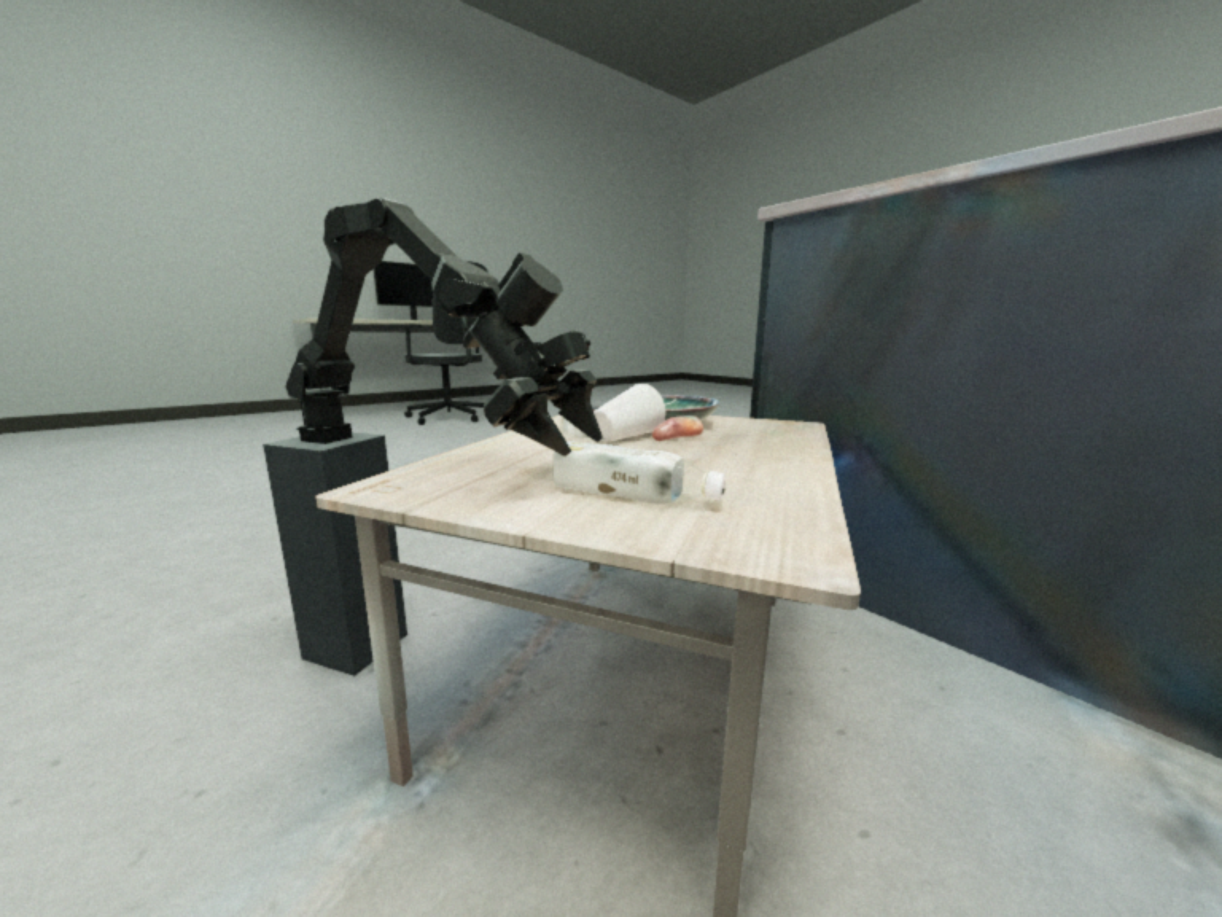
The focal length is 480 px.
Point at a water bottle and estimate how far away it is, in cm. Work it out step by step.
Position in the image: (622, 465)
Endpoints: (552, 465), (706, 483)
Span in the image = √((706 − 552)² + (483 − 465)²) = 155 px
Physical span ≈ 19.0 cm
Depth = focal length × physical span ÷ span in the image = 480 × 19.0 ÷ 155 = 58.8 cm
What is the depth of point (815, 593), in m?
0.378
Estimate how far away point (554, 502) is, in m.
0.568
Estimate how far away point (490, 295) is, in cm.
59.5
